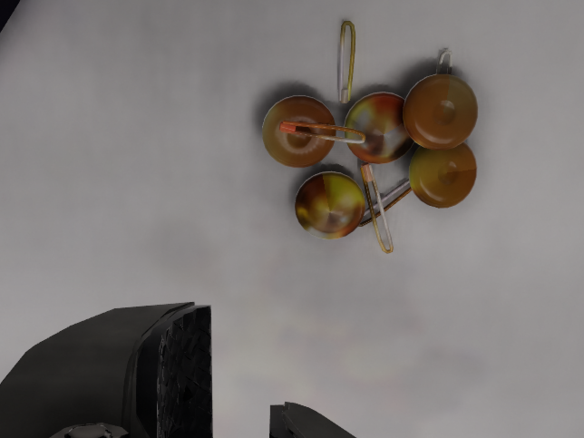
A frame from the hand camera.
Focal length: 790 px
how much do i slide the jaws over and up or down so they're lined up on the orange-brown button @ (287, 149)
In cm, please. Just the number. Count right and down as positive.
(+1.2, -4.4)
The point at (1, 24): nearer than 26 cm to the end effector's fingertips?
yes
Euclidean distance, fingertips → the point at (35, 48)? In cm, please. Just the number.
11.9
